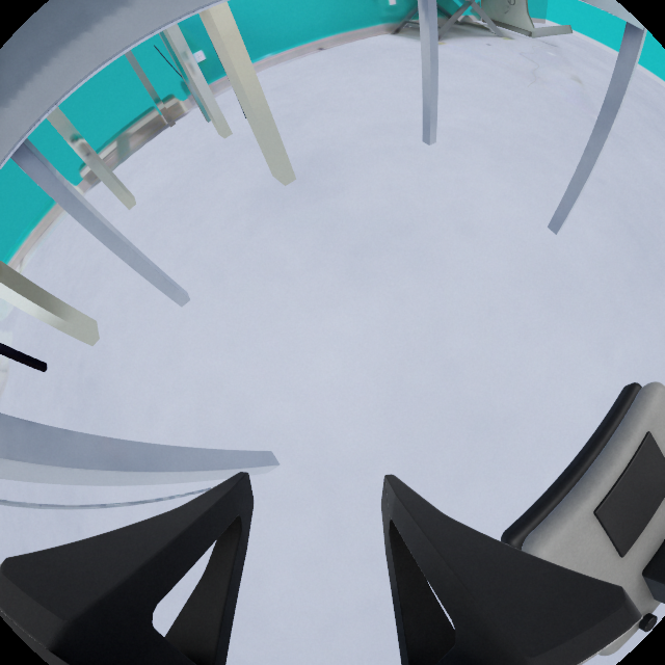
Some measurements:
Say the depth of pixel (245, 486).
About 81 millimeters.
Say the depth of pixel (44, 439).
About 153 millimeters.
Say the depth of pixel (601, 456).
About 375 millimeters.
